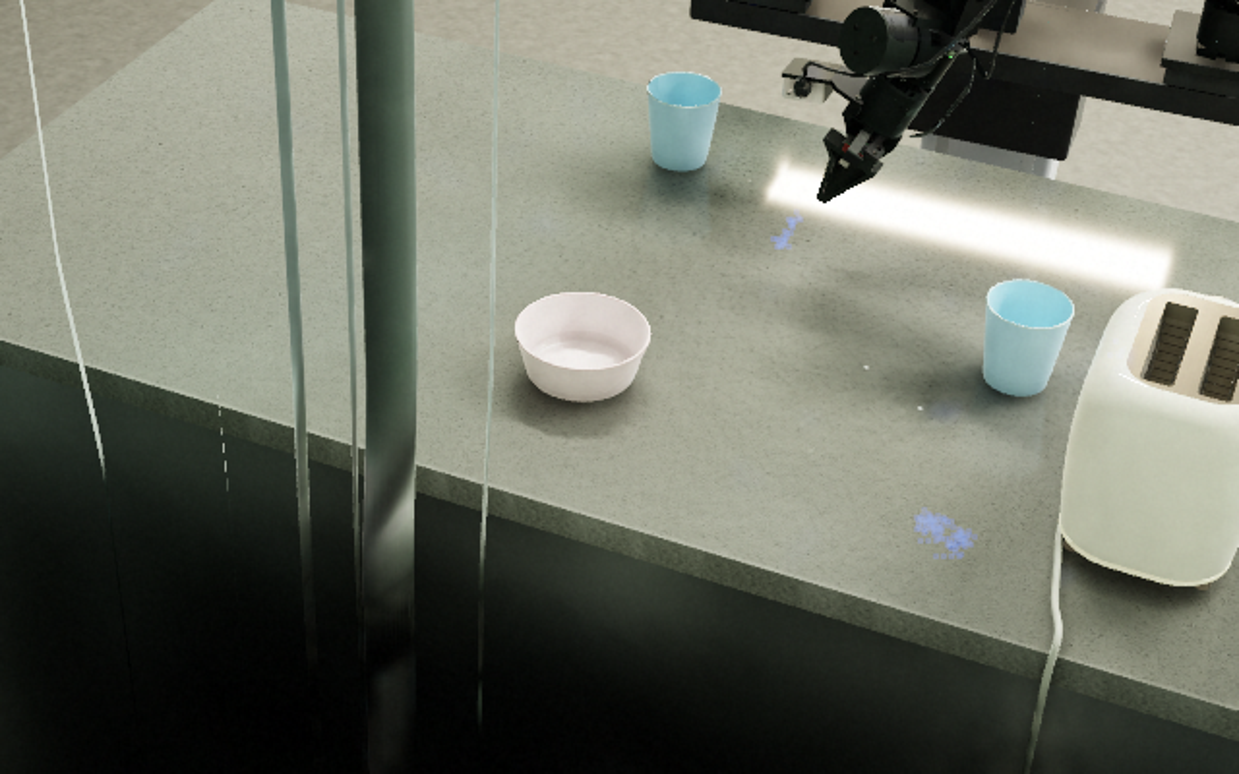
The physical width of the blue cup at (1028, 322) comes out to 0.07 metres.
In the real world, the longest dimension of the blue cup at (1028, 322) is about 0.11 metres.
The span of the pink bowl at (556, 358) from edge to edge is 0.12 metres.
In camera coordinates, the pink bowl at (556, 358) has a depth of 1.82 metres.
